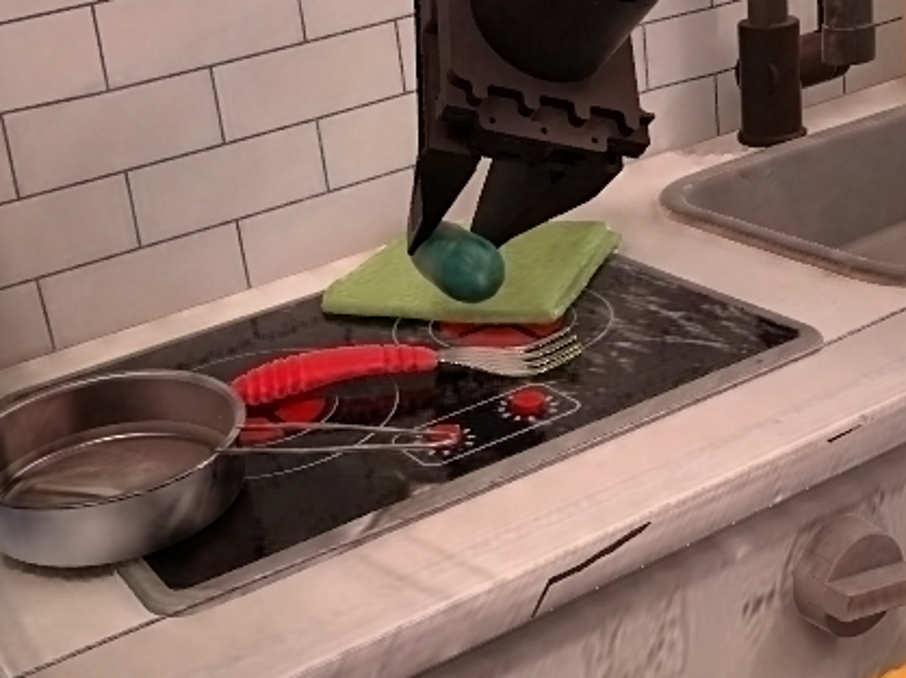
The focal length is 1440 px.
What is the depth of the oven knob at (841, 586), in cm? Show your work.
Actual size ≈ 4.2 cm
Edge pixels: (804, 617), (896, 541)
Size in pixels = √((896 - 804)² + (617 - 541)²) = 119 px
Depth = focal length · actual size / size in pixels = 1440 · 4.2 / 119 = 50.8 cm
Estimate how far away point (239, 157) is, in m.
0.67
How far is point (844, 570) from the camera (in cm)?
49.8
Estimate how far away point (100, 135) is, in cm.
63.2
